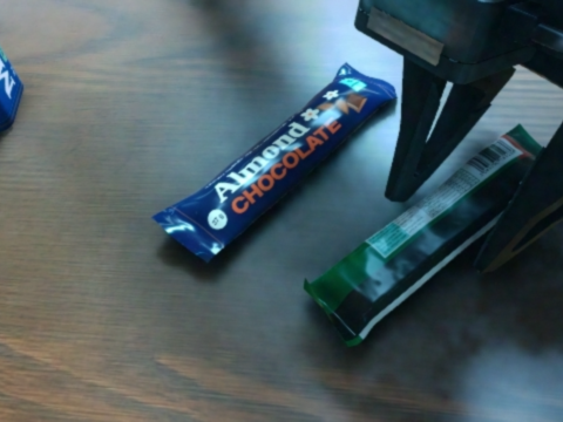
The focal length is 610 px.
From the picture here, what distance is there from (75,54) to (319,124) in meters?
0.179

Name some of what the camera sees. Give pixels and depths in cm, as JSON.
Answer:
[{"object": "dark blue chocolate bar", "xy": [304, 148], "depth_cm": 29.1}]

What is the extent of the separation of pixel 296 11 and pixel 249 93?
0.075m

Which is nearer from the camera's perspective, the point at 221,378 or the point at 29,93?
the point at 221,378

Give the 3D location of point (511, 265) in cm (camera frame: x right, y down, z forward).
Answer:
(9.6, 2.3, 25.8)

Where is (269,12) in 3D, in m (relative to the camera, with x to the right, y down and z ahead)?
(-0.008, -0.124, 0.382)

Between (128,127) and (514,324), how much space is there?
218 mm

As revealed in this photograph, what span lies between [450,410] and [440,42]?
0.441ft

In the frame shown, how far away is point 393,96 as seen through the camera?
1.032 ft

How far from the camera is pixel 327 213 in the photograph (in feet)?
0.935

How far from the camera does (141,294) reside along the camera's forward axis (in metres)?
0.270

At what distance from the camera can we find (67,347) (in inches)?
10.19

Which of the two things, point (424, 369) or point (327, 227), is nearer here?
point (424, 369)

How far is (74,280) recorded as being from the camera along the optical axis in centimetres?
27.9

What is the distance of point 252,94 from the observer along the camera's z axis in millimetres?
340

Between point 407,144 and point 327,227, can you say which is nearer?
point 407,144

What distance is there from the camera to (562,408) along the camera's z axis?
0.222 meters

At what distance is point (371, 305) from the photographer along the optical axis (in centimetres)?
24.1
